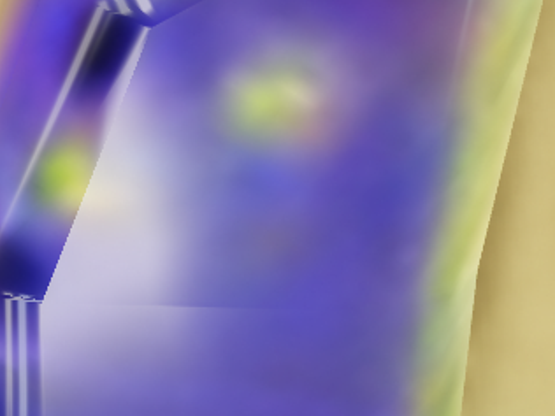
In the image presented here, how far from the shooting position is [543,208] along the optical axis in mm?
143

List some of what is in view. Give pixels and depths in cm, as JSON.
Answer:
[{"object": "blue utility knife", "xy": [260, 297], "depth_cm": 11.9}]

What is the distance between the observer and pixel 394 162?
0.115m

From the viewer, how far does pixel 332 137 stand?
114 mm

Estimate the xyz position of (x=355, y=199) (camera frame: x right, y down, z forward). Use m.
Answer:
(0.005, -0.001, 0.116)

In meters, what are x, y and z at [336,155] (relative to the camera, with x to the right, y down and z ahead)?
(0.003, -0.003, 0.114)

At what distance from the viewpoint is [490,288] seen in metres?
0.147

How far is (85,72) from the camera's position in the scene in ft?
0.358

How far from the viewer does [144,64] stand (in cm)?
10.9

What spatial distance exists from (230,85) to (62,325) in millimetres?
19

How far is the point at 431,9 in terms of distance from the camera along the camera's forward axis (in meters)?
0.110

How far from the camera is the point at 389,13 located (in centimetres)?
10.9
